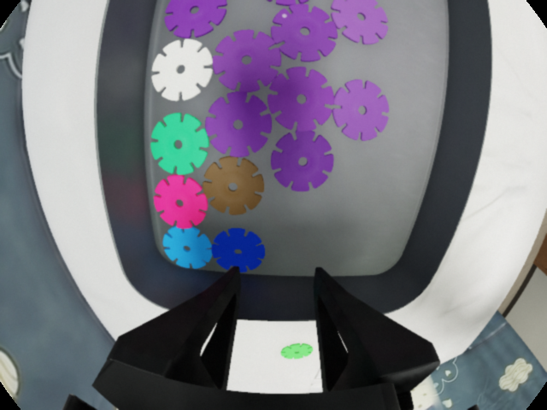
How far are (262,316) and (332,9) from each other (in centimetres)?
17.0

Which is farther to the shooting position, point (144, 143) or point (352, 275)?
point (352, 275)

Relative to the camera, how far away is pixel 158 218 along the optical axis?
123 millimetres

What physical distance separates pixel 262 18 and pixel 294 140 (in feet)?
0.22

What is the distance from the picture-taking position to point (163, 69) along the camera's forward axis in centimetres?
8.8

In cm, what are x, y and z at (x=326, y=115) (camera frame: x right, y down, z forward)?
(2.6, -4.4, 10.3)

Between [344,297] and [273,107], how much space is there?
0.09 m

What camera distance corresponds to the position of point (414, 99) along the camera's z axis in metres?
0.10

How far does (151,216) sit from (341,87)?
127 millimetres

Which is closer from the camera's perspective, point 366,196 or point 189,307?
point 189,307

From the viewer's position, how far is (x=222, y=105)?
0.10m

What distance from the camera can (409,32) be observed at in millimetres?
83

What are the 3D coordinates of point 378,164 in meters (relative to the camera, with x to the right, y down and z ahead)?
(0.059, -0.023, 0.116)

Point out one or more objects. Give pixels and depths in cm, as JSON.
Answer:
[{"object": "green snowflake block", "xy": [185, 131], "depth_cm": 10.2}, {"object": "dark grey storage tray", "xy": [429, 130], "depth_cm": 10.8}, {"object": "purple snowflake block", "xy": [279, 158], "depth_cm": 11.1}, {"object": "blue snowflake block", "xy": [253, 239], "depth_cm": 12.9}]

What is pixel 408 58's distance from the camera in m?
0.09

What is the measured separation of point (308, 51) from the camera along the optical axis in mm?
89

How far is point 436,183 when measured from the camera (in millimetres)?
113

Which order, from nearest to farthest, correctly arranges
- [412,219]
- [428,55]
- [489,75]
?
[489,75] < [428,55] < [412,219]
